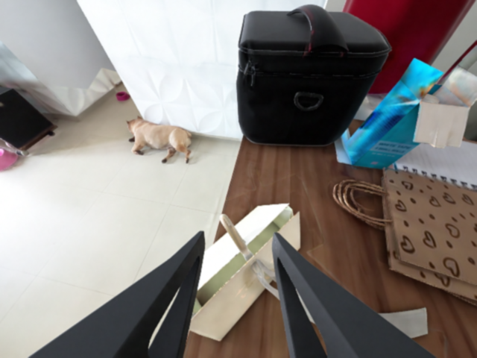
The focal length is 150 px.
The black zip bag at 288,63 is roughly nineteen centimetres across.
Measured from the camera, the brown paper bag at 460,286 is sixteen centimetres away.
